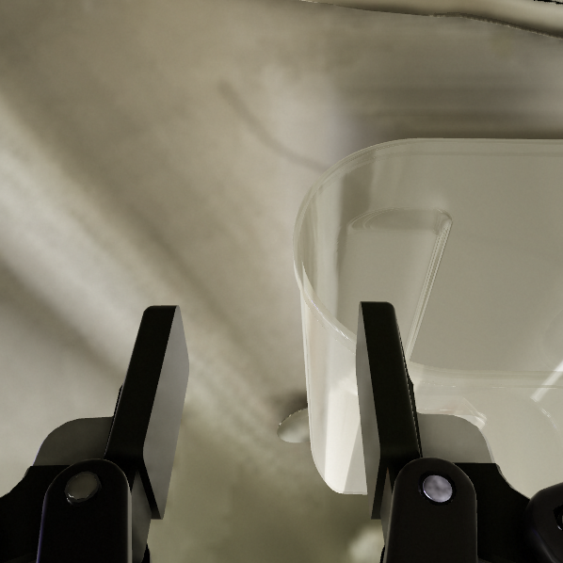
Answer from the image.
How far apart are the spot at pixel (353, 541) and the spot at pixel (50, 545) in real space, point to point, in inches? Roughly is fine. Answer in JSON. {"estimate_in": 24}
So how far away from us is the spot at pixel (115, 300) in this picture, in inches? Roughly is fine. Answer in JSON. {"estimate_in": 11}
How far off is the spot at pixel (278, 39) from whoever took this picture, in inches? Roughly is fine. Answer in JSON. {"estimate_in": 7}
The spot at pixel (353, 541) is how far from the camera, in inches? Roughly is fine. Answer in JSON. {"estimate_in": 25}
